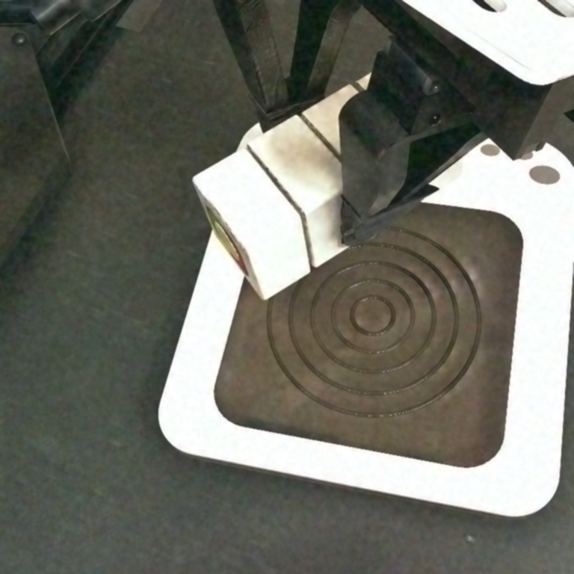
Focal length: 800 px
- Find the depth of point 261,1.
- roughly 24 cm
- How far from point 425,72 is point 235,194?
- roughly 9 cm
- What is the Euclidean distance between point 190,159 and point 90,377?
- roughly 12 cm
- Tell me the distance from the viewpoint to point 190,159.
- roughly 42 cm
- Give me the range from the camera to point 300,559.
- roughly 32 cm
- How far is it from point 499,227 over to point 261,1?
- roughly 15 cm
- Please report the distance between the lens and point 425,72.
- roughly 19 cm
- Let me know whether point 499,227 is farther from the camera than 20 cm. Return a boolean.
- true
